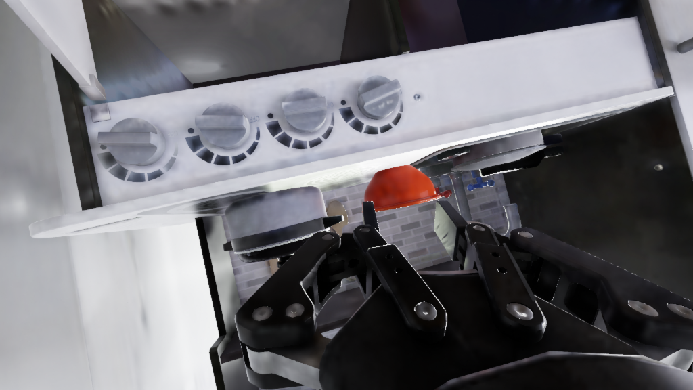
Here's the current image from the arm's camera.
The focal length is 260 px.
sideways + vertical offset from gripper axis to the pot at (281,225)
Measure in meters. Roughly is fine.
left by 0.11 meters / down by 0.05 meters
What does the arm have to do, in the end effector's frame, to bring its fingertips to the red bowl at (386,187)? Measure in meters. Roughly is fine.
right by 0.01 meters / down by 0.03 meters / forward by 0.15 meters
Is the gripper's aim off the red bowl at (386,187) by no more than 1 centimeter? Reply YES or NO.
NO
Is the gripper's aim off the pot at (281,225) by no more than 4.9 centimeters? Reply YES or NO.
NO
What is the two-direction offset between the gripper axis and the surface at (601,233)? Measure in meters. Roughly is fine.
right by 0.35 meters / down by 0.12 meters
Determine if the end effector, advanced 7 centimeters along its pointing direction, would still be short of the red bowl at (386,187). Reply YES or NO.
YES
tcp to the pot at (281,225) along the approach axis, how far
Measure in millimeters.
88 millimeters
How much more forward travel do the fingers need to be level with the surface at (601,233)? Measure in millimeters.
197 millimeters
